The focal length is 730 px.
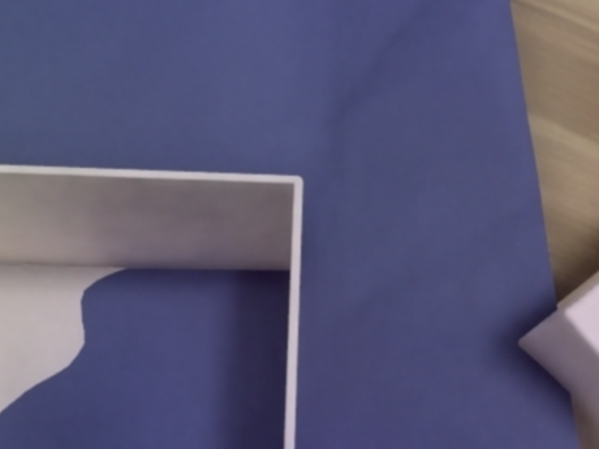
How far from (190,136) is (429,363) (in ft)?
0.336

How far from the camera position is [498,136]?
20.2cm

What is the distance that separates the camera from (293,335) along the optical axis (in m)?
0.140

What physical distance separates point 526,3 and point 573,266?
0.098 meters

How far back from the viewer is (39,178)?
0.504 ft

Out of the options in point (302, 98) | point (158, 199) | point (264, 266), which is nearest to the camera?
point (158, 199)

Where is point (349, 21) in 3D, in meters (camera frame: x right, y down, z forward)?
(0.017, -0.067, 0.239)

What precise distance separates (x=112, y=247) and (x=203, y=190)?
0.051 metres

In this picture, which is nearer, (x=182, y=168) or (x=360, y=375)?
(x=360, y=375)

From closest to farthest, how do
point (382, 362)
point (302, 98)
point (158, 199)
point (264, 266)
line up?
point (158, 199) < point (382, 362) < point (264, 266) < point (302, 98)

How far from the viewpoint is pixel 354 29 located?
0.777 feet

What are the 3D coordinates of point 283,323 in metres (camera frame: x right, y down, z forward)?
(-0.005, 0.028, 0.205)

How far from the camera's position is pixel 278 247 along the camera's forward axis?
19.2 centimetres

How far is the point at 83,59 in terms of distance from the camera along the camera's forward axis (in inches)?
9.42

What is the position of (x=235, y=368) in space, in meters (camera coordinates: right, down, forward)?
(-0.018, 0.040, 0.201)

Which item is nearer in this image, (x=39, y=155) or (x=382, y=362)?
(x=382, y=362)

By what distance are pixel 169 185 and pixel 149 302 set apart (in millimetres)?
64

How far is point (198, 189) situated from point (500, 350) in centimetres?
8.3

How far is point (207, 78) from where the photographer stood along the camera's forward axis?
9.30 inches

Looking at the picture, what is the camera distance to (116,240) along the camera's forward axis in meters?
0.190

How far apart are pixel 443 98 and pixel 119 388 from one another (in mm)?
123

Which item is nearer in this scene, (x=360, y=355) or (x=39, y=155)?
(x=360, y=355)

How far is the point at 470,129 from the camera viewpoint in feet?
0.675
